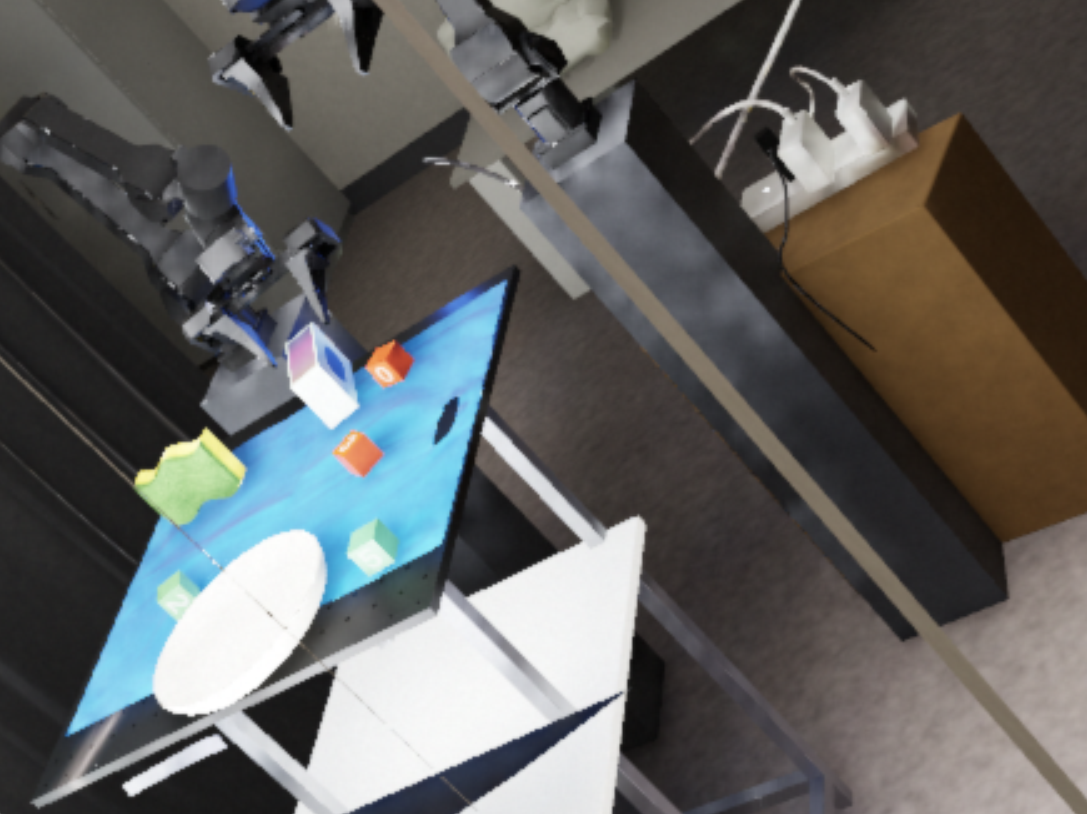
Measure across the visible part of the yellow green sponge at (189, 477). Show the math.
True size ≈ 6.9 cm
Edges: (165, 451), (209, 499)
Size in the image = √((209 − 165)² + (499 − 451)²) = 65 px
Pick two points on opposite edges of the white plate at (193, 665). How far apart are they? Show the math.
True size ≈ 20.2 cm
Edges: (162, 706), (322, 546)
Size in the image = √((322 − 162)² + (706 − 546)²) = 226 px
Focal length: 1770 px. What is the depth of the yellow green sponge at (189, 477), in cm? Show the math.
Distance = focal length × true size / size in the image = 1770 × 6.9 / 65 = 187.9 cm
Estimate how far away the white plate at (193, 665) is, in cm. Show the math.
Distance = focal length × true size / size in the image = 1770 × 20.2 / 226 = 158.2 cm
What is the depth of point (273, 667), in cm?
148.7
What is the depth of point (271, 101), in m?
1.561
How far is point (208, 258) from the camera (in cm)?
181.9
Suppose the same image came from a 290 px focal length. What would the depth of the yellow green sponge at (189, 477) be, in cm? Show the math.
Distance = focal length × true size / size in the image = 290 × 6.9 / 65 = 30.8 cm
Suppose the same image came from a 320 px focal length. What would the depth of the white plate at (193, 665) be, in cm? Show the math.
Distance = focal length × true size / size in the image = 320 × 20.2 / 226 = 28.6 cm
